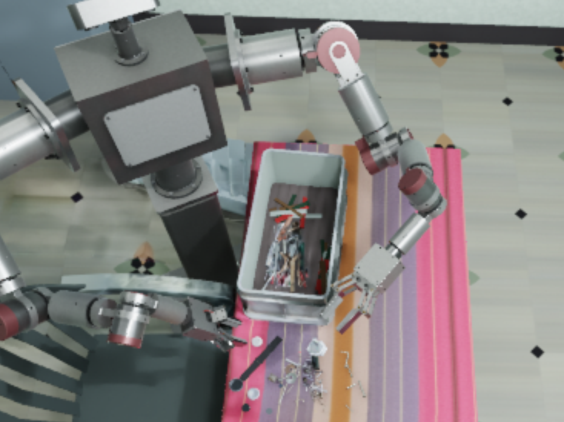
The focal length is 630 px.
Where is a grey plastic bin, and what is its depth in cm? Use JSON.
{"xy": [305, 195], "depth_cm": 181.0}
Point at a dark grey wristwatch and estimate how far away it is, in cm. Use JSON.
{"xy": [258, 361], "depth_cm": 162.3}
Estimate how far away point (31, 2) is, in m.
2.33
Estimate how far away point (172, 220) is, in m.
1.68
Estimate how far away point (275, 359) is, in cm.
163.0
